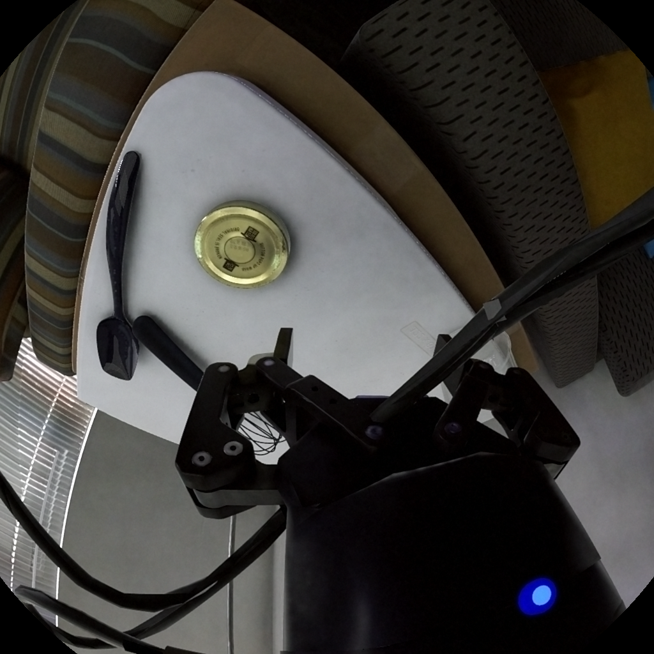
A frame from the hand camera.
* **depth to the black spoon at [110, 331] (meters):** 0.240
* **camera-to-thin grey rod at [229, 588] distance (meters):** 0.462
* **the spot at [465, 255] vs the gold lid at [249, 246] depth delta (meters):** 0.064
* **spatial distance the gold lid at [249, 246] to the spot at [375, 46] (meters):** 0.173
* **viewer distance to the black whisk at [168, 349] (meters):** 0.241
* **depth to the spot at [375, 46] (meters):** 0.127
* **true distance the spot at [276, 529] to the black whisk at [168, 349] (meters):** 0.213
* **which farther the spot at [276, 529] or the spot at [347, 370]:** spot at [347, 370]
